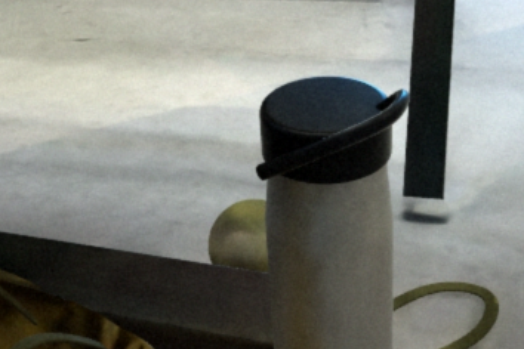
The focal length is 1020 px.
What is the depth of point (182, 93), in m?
1.001
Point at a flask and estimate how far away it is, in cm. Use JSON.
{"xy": [344, 132], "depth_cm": 38.3}
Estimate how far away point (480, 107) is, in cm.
93.2
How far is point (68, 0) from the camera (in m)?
1.249
